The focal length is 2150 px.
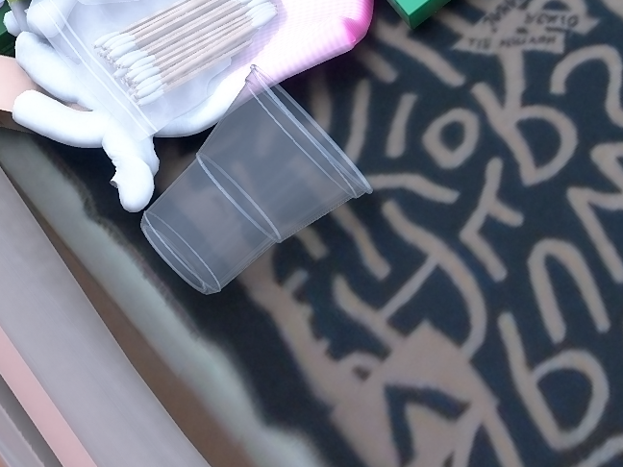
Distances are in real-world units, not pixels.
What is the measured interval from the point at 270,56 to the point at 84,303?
0.122 m

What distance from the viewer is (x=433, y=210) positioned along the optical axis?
812mm

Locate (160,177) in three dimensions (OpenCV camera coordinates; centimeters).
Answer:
(-6.0, -2.2, 85.7)

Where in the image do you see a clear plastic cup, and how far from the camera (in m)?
[239,184], 0.784 m

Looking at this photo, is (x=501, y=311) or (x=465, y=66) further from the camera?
(x=465, y=66)

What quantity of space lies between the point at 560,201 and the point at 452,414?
0.091 m

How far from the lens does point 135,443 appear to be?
1.388ft

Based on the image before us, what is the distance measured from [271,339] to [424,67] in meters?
0.124

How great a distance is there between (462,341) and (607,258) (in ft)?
0.197

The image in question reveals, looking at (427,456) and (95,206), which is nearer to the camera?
(427,456)

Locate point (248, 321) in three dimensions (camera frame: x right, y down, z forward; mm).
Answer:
(-24, 33, 815)

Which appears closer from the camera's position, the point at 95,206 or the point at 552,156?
the point at 552,156

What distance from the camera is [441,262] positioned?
31.55 inches

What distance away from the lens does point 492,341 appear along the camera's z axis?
78.1cm

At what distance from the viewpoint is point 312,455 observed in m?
0.782

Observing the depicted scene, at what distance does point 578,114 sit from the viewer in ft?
2.663

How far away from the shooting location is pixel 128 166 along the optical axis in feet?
2.723

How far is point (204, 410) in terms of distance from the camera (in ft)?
2.640
